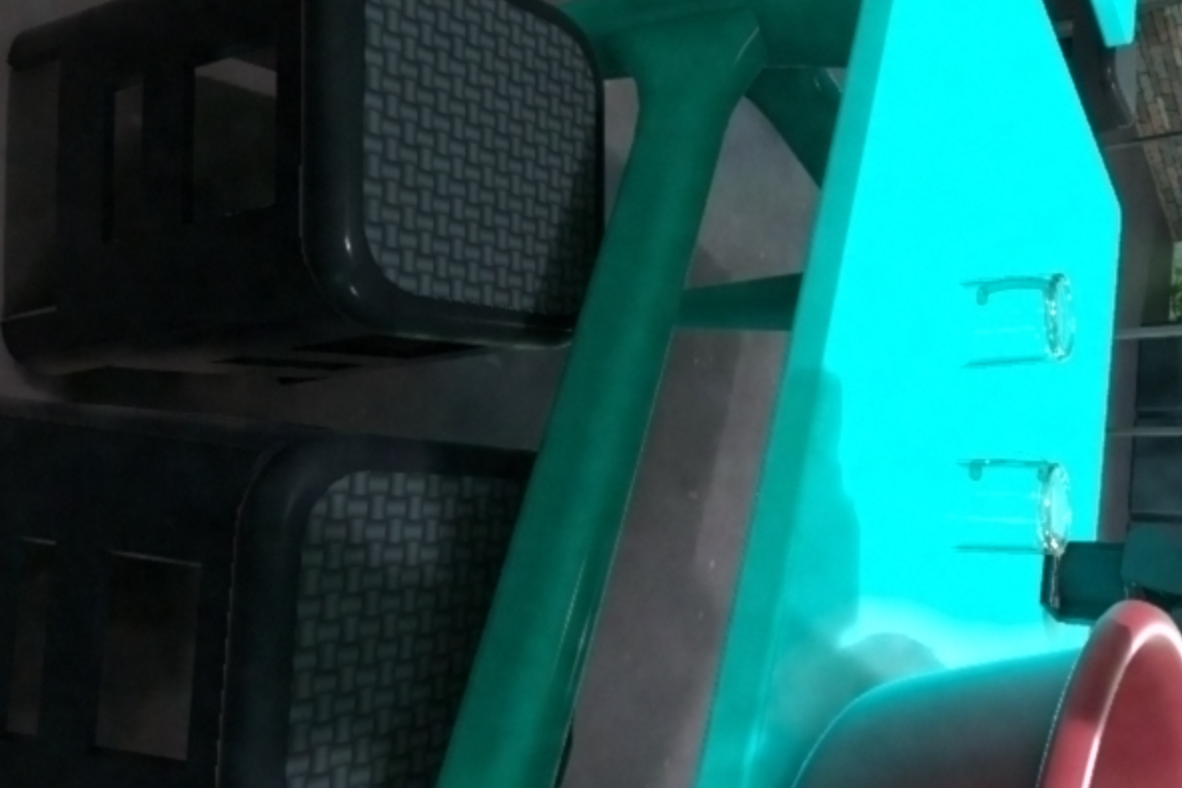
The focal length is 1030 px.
To grasp the clear glass seen at [977, 503], the gripper must open about 9.3 centimeters.
From the lens, the clear glass seen at [977, 503] is about 67.2 centimeters away.
The image puts the black stool seen at [326, 611] at a depth of 60.4 centimeters.
